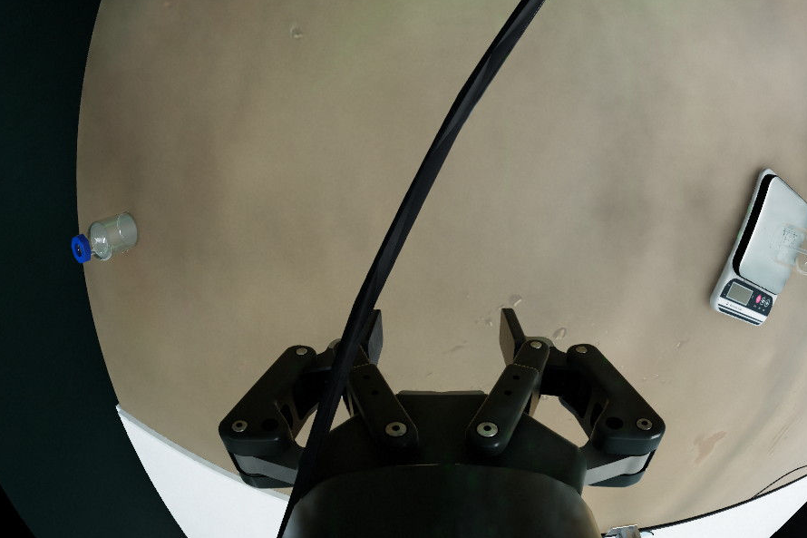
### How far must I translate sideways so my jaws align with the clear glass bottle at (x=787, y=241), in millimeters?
Right 430 mm.

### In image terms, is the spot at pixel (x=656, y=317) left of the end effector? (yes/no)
No.

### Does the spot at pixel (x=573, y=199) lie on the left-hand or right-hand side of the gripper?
Right.

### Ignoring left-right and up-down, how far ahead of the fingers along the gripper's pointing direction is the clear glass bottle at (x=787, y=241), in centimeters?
10.1 cm.

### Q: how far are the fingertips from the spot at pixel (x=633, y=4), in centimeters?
37.4 cm.

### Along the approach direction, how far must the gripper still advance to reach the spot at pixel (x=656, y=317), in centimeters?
17.1 cm.

